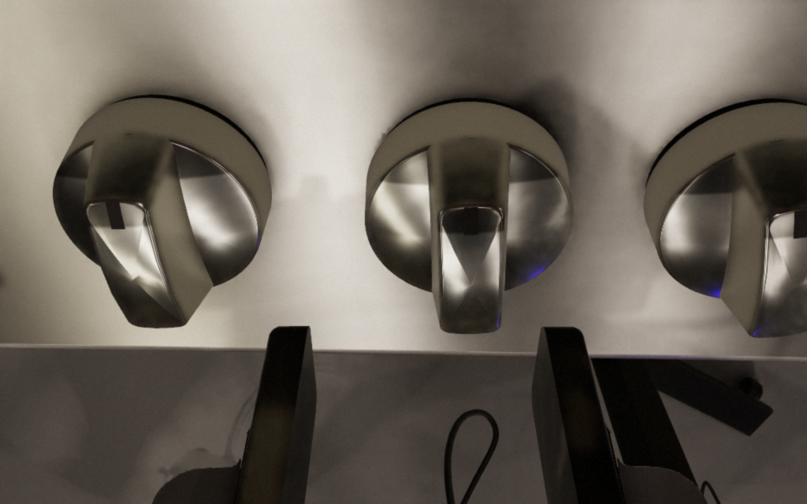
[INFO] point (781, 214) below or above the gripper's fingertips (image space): above
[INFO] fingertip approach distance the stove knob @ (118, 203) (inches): 1.2
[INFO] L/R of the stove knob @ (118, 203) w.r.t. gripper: left
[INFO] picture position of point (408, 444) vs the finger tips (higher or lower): lower
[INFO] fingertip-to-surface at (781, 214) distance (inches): 3.1
